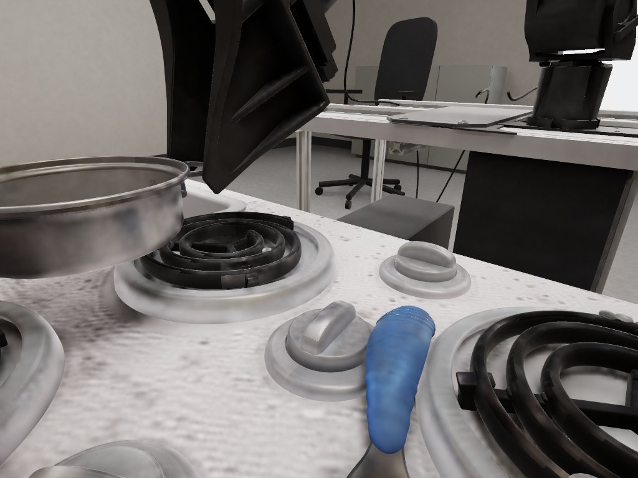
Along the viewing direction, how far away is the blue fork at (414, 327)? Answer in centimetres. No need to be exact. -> 15 cm.
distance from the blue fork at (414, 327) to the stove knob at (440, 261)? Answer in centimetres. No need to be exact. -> 8 cm.
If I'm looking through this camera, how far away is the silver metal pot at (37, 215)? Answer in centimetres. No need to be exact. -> 13 cm.
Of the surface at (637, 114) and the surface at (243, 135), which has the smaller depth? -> The surface at (243, 135).
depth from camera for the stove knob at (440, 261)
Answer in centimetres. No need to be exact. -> 22 cm.
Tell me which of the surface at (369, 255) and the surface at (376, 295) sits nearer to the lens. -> The surface at (376, 295).
